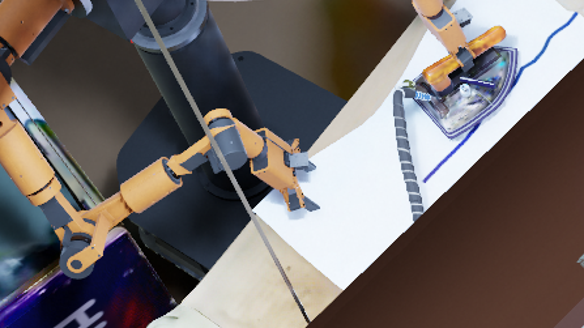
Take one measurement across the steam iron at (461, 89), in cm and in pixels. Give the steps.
Actual size ≈ 20.1 cm
Endpoints: (424, 112), (517, 56)
Apparent size = √((517 − 424)² + (112 − 56)²) = 109 px
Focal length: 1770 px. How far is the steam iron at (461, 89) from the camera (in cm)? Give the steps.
Distance = focal length × actual size ÷ apparent size = 1770 × 20.1 ÷ 109 = 326.4 cm
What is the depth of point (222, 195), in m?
3.713
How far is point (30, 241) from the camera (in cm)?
327.0
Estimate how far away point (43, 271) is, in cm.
319.7
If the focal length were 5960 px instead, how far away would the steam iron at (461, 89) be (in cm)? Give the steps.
Distance = focal length × actual size ÷ apparent size = 5960 × 20.1 ÷ 109 = 1099.0 cm
